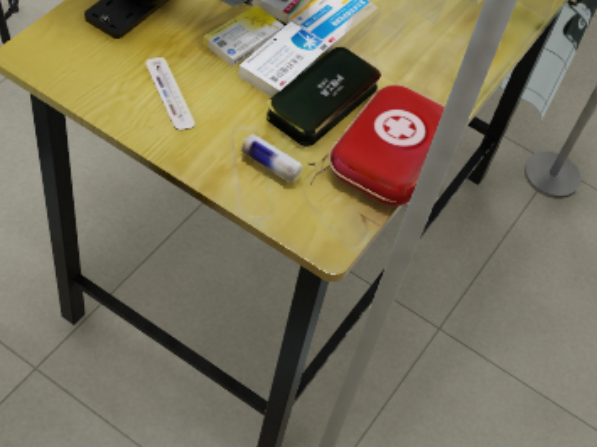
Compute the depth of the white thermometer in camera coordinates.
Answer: around 1.34 m
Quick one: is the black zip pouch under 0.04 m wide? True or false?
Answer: false
